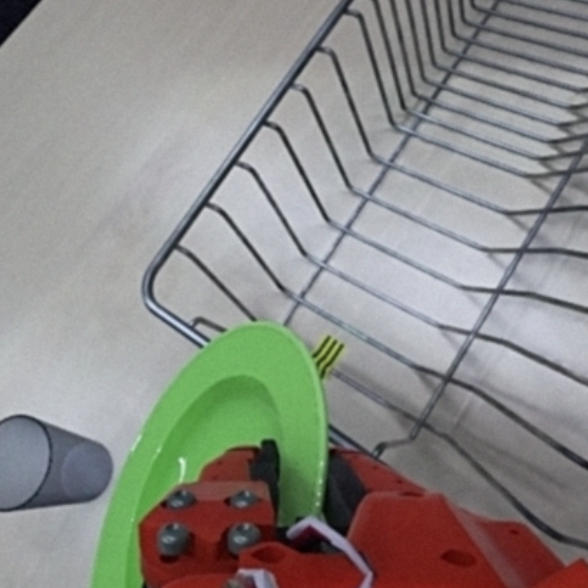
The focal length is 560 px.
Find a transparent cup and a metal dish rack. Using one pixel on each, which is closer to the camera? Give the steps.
Transparent cup: pixel (22, 451), depth ≈ 31.0 cm
Metal dish rack: pixel (237, 152), depth ≈ 27.5 cm
Depths: 27.5 < 31.0
Closer: metal dish rack
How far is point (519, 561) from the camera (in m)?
0.09
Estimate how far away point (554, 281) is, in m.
0.30
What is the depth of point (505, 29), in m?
0.37
